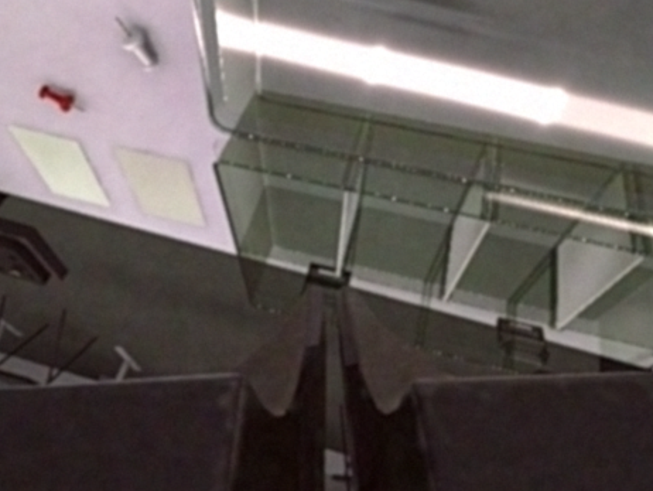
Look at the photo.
Query: Please report the distance between the lens and the surface at (629, 484).
Result: Approximately 0.028 meters.
Query: Report the point-to-point distance between the surface at (505, 447) and the surface at (629, 484).
Result: Approximately 0.007 meters.
Query: How far apart, point to point, are the surface at (399, 365) and the surface at (594, 486)?
Result: Approximately 0.055 meters.
Query: Need depth of the surface at (399, 365) from the camera.
Result: Approximately 0.083 meters.
Query: depth of the surface at (594, 486)
Result: Approximately 0.028 meters.
Query: Of the surface at (44, 442) and the surface at (304, 333), which sits deeper in the scene?
Result: The surface at (304, 333).
Query: what is distance between the surface at (44, 442) and the surface at (356, 361)
Result: Approximately 0.063 meters.
Query: What's the range from the camera to the surface at (505, 447)?
Result: Approximately 0.030 meters.
